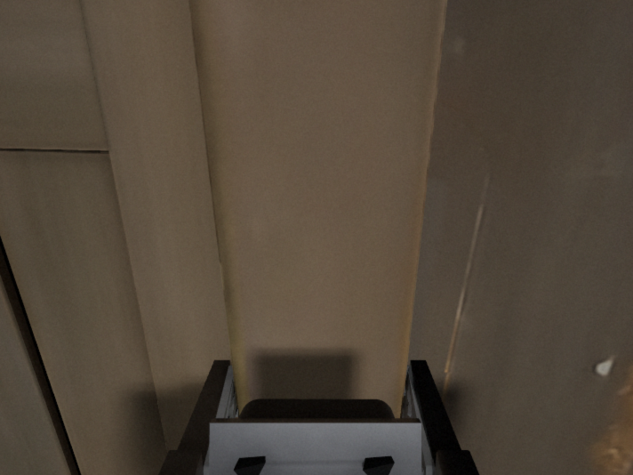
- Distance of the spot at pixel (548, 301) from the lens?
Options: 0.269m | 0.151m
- 0.269m
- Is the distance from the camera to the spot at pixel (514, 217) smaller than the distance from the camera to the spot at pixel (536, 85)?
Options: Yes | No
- No
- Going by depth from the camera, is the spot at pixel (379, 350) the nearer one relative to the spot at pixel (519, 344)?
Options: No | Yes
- Yes
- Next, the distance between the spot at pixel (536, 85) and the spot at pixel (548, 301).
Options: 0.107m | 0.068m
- 0.107m
